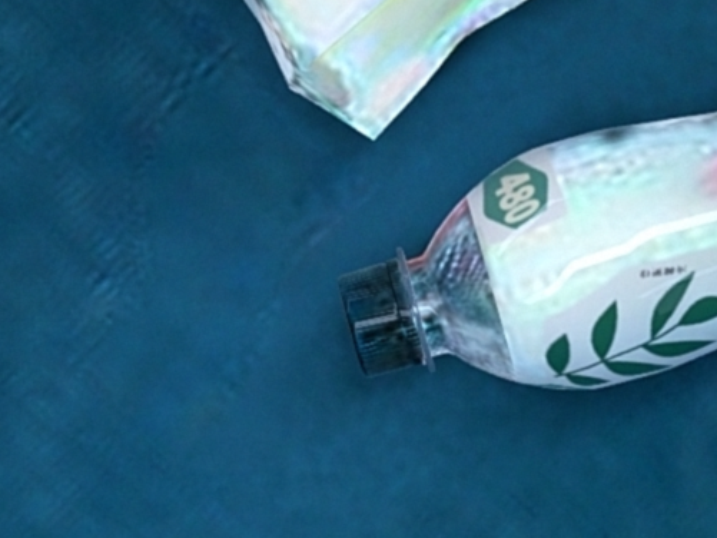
The camera sees the drink bottle seen at (647, 208) at a depth of 1.35 metres.
The camera sees pixel (577, 225) at a depth of 1.35 metres.
The camera sees pixel (477, 447) at a depth of 1.41 metres.
The camera sees pixel (222, 248) at a depth of 1.43 metres.
